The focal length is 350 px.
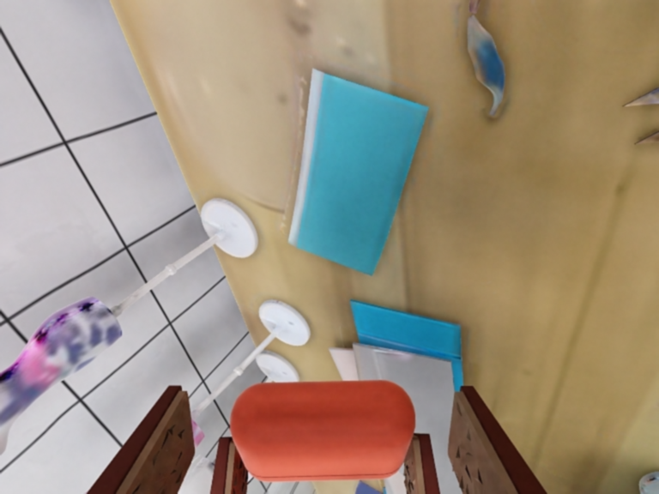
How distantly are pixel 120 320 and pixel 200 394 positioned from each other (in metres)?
0.16

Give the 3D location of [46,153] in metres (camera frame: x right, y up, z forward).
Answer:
(-0.214, 0.071, 0.266)

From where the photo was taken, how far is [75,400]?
0.31 meters

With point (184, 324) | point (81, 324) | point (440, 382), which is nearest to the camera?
point (81, 324)

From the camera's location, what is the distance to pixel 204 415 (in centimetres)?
44.4

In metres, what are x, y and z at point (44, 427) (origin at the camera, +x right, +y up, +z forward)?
(-0.235, -0.149, 0.290)

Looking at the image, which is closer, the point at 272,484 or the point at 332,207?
the point at 332,207

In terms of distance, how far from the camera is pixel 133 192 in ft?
1.07

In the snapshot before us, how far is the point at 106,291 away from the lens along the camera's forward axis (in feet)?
1.04

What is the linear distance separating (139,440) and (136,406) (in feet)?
1.12

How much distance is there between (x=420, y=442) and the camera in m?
0.11

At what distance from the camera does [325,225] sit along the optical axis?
27.0 centimetres

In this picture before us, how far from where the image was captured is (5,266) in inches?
10.01

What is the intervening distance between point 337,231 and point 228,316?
0.25 m

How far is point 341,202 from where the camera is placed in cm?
25.2

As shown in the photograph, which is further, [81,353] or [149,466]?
[81,353]

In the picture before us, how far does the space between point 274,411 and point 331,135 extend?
17.2 cm
